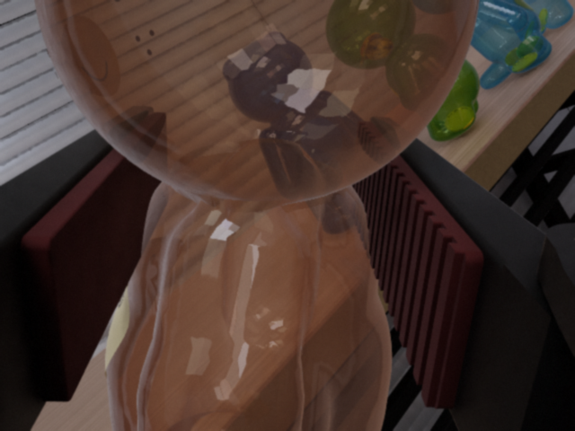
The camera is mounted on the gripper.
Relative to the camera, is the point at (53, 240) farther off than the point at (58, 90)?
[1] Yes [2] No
2
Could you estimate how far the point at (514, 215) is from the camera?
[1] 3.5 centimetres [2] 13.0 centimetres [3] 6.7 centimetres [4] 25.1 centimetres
3
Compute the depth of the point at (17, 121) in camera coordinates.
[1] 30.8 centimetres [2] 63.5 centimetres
2
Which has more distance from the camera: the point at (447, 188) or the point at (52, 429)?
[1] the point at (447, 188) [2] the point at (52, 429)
2
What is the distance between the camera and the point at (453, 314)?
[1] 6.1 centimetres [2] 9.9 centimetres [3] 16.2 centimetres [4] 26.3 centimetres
1
